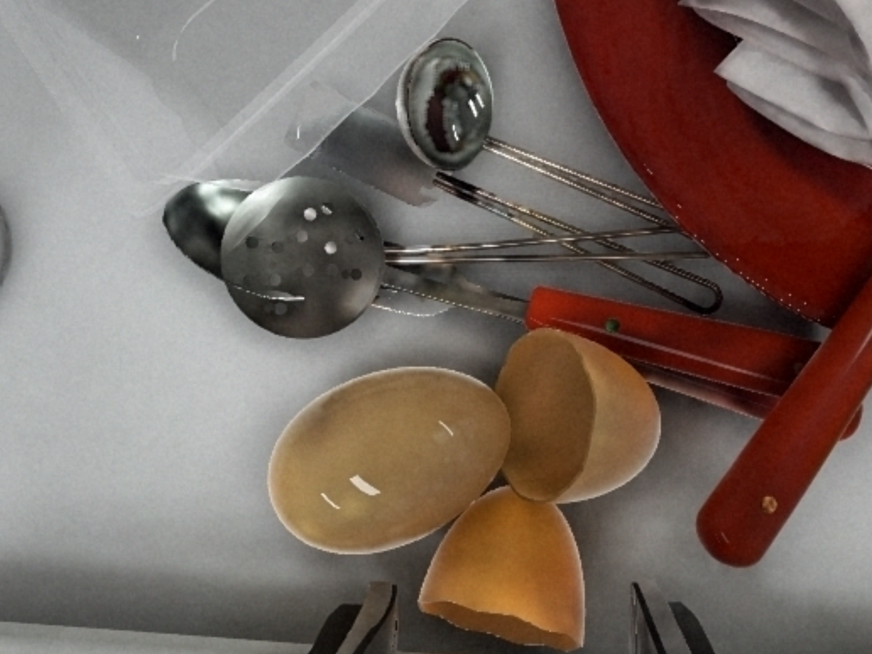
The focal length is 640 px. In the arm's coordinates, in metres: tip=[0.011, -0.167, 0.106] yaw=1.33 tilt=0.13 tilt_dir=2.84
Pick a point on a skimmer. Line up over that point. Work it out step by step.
Skimmer: pixel (277, 218)
Going straight down, the gripper lands at: (514, 573)
Gap right in the picture ≈ -0.067 m
Gap up in the picture ≈ 0.103 m
Picture right, in the arm's axes = (cos(yaw), sin(yaw)) = (cos(1.33), sin(1.33)) = (0.238, 0.971)
Picture up, in the arm's axes = (-sin(yaw), cos(yaw)) = (-0.971, 0.238)
Move = gap right × picture right + gap up × picture up = -0.067 × (0.238, 0.971) + 0.103 × (-0.971, 0.238) = (-0.116, -0.041) m
Goal = tip + move = (0.011, -0.167) + (-0.116, -0.041) = (-0.105, -0.208) m
Length of the move = √((-0.116)² + (-0.041)²) = 0.123 m
Lined up to begin with (within 0.02 m)? 0.123 ≥ 0.02, so no
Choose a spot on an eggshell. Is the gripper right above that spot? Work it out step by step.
Eggshell: pixel (558, 441)
Going straight down, the gripper lands at: (514, 573)
Gap right in the picture ≈ 0.013 m
Gap up in the picture ≈ 0.038 m
Picture right, in the arm's axes = (cos(yaw), sin(yaw)) = (cos(1.33), sin(1.33)) = (0.238, 0.971)
Picture up, in the arm's axes = (-sin(yaw), cos(yaw)) = (-0.971, 0.238)
Move = gap right × picture right + gap up × picture up = 0.013 × (0.238, 0.971) + 0.038 × (-0.971, 0.238) = (-0.034, 0.022) m
Goal = tip + move = (0.011, -0.167) + (-0.034, 0.022) = (-0.023, -0.145) m
Length of the move = √((-0.034)² + 0.022²) = 0.040 m
Lined up (within 0.02 m)? 0.040 ≥ 0.02, so no
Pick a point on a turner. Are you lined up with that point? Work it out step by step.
Turner: pixel (377, 154)
Going straight down, the gripper lands at: (514, 573)
Gap right in the picture ≈ -0.040 m
Gap up in the picture ≈ 0.123 m
Picture right, in the arm's axes = (cos(yaw), sin(yaw)) = (cos(1.33), sin(1.33)) = (0.238, 0.971)
Picture up, in the arm's axes = (-sin(yaw), cos(yaw)) = (-0.971, 0.238)
Move = gap right × picture right + gap up × picture up = -0.040 × (0.238, 0.971) + 0.123 × (-0.971, 0.238) = (-0.129, -0.010) m
Goal = tip + move = (0.011, -0.167) + (-0.129, -0.010) = (-0.118, -0.177) m
Length of the move = √((-0.129)² + (-0.010)²) = 0.129 m
Lined up (within 0.02 m)? 0.129 ≥ 0.02, so no
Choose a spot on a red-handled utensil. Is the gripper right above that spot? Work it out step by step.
Red-handled utensil: pixel (778, 365)
Going straight down, the gripper lands at: (514, 573)
Gap right in the picture ≈ 0.069 m
Gap up in the picture ≈ 0.061 m
Picture right, in the arm's axes = (cos(yaw), sin(yaw)) = (cos(1.33), sin(1.33)) = (0.238, 0.971)
Picture up, in the arm's axes = (-sin(yaw), cos(yaw)) = (-0.971, 0.238)
Move = gap right × picture right + gap up × picture up = 0.069 × (0.238, 0.971) + 0.061 × (-0.971, 0.238) = (-0.043, 0.082) m
Goal = tip + move = (0.011, -0.167) + (-0.043, 0.082) = (-0.032, -0.085) m
Length of the move = √((-0.043)² + 0.082²) = 0.093 m
Lined up (within 0.02 m)? 0.093 ≥ 0.02, so no
